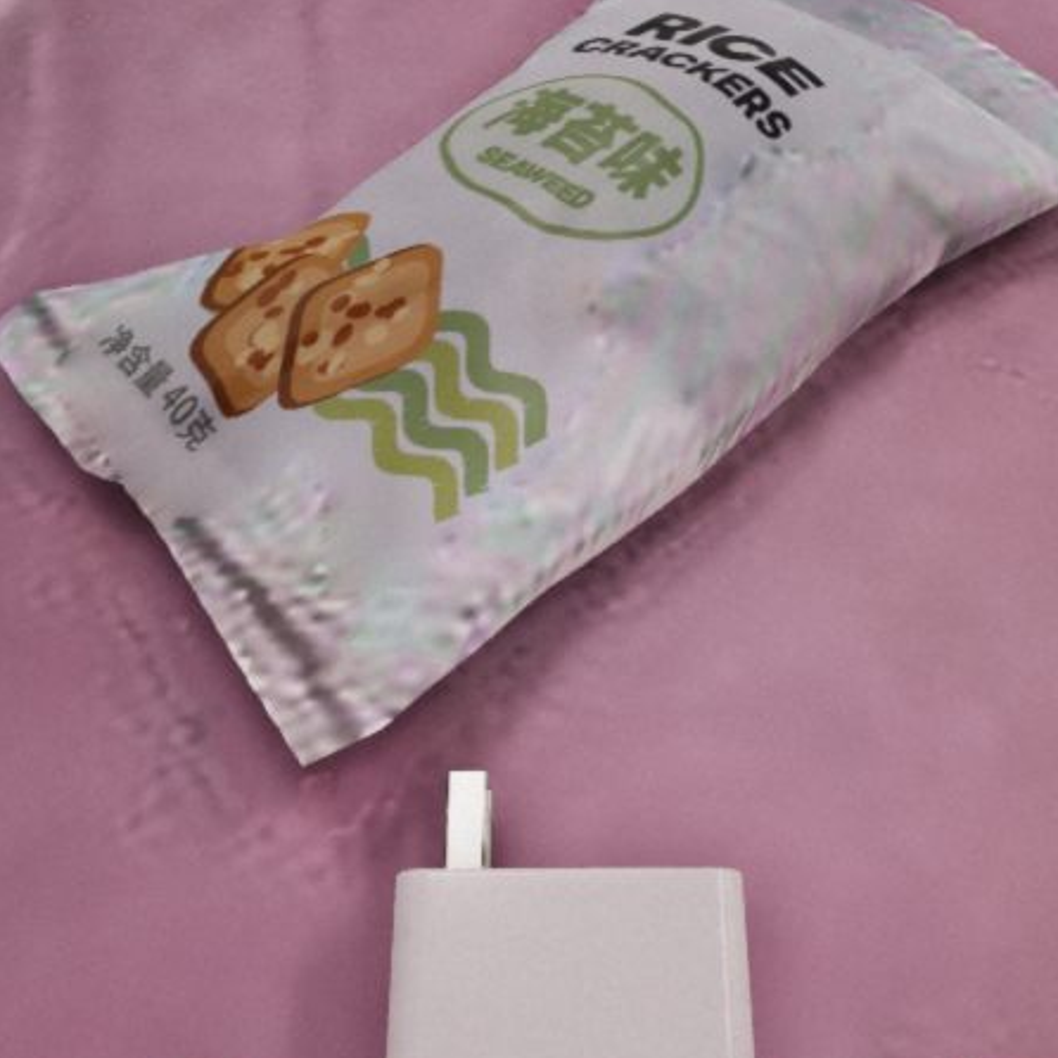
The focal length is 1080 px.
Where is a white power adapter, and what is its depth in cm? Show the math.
Location: (532, 1009)
Opposite edges: (389, 1023), (751, 1023)
Size in pixels = 751 − 389 = 362 px
True size ≈ 4.9 cm
Distance from the camera = focal length × true size / size in pixels = 1080 × 4.9 / 362 = 14.6 cm
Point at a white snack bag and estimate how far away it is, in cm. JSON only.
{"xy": [632, 181], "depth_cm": 18.7}
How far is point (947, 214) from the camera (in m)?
0.209
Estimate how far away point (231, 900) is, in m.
0.178
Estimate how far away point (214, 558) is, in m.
0.185
